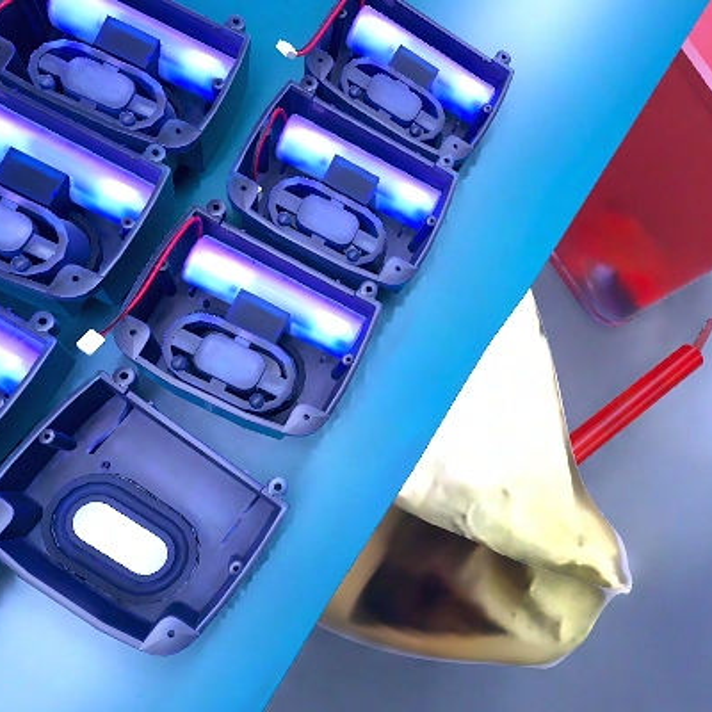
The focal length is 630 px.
Input: Judging by the image, how wide do you think the dark blue housing near (52, 456) is (metres)?
Output: 0.078 m.
Input: Can you measure the dark blue housing near (52, 456) to the assembled speaker near (353, 187) (metres)?
Output: 0.142 m.
